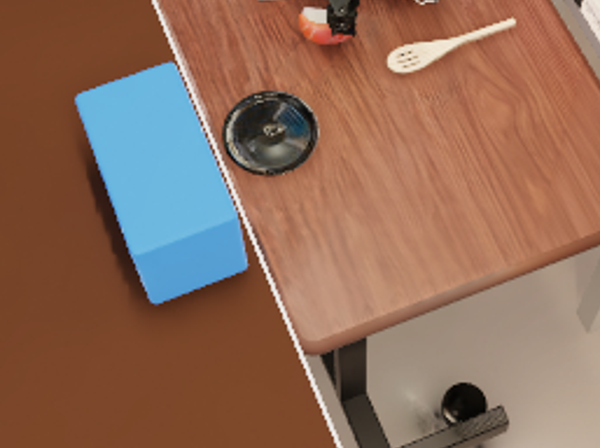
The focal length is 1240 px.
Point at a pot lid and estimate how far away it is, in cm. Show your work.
Position in the image: (271, 120)
Opposite edges: (221, 134), (319, 134)
Apparent size = 319 - 221 = 98 px
Physical size ~ 9.9 cm
Distance from the camera = focal length * physical size / apparent size = 1240 * 9.9 / 98 = 125.3 cm
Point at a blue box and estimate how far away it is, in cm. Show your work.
Position in the image: (131, 143)
Opposite edges: (123, 78), (204, 286)
Apparent size = sqrt((204 - 123)**2 + (286 - 78)**2) = 223 px
Physical size ~ 19.1 cm
Distance from the camera = focal length * physical size / apparent size = 1240 * 19.1 / 223 = 106.2 cm
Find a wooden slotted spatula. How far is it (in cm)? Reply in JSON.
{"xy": [419, 61], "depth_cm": 129.5}
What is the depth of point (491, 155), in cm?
124.7
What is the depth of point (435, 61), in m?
1.300
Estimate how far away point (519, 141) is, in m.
1.254
